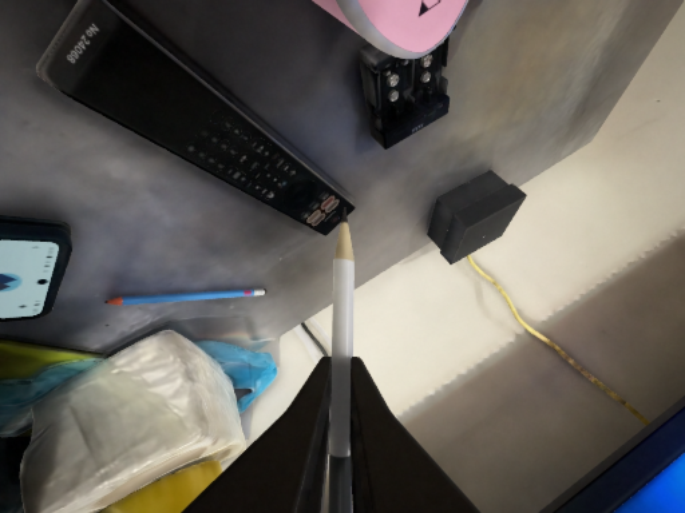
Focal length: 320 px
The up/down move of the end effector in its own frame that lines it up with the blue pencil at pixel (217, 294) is 3.8 in down.
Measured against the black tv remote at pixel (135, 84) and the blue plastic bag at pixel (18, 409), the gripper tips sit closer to the black tv remote.
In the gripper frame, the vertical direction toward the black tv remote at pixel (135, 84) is up.
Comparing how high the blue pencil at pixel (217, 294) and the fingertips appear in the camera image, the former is higher.
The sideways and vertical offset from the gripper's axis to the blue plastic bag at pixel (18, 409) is 11.5 in left and 6.5 in down.
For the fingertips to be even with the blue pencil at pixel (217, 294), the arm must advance 8.0 in.
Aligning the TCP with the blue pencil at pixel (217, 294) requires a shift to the left.
